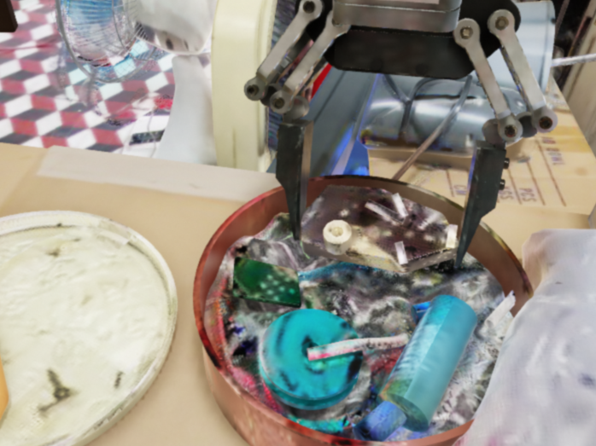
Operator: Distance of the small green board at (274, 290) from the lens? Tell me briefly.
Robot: It's roughly 272 millimetres from the lens.
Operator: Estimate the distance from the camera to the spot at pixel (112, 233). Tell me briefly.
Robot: It's 341 millimetres away.
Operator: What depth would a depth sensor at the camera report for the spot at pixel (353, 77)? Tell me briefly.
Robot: It's 602 millimetres away.
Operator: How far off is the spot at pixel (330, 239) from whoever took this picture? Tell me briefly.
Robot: Roughly 281 millimetres.
